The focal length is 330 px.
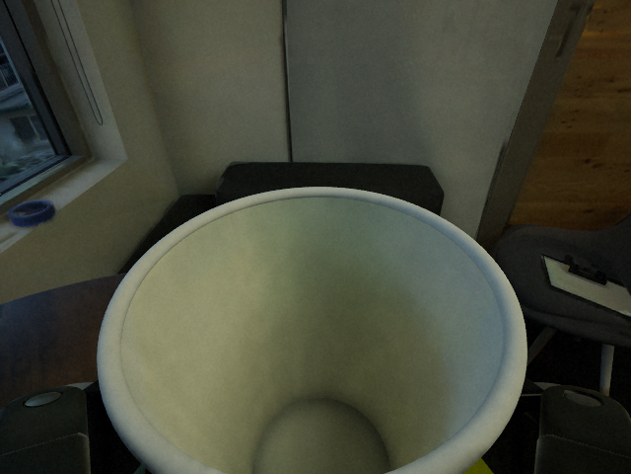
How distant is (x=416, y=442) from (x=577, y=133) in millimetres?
1758

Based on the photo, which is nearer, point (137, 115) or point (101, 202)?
point (101, 202)

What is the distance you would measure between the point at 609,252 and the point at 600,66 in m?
0.73

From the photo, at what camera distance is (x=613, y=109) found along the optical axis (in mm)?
1335

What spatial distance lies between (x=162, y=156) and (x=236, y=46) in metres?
0.58

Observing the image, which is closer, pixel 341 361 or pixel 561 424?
pixel 561 424

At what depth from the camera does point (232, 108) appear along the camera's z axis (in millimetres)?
1422

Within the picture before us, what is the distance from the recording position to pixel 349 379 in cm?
15.0

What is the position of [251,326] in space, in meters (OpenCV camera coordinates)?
(-0.024, 0.034, 0.125)

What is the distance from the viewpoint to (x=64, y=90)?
110.0cm

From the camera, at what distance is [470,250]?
0.265 feet

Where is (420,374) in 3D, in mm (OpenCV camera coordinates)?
(35, 46, 109)

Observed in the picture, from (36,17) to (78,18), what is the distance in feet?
0.39

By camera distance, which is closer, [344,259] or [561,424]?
[561,424]

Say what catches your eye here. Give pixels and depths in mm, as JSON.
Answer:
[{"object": "blue tape roll", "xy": [21, 220], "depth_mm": 856}]

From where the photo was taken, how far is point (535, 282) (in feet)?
4.02

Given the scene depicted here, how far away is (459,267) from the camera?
8.6cm

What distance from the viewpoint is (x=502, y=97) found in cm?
132.8
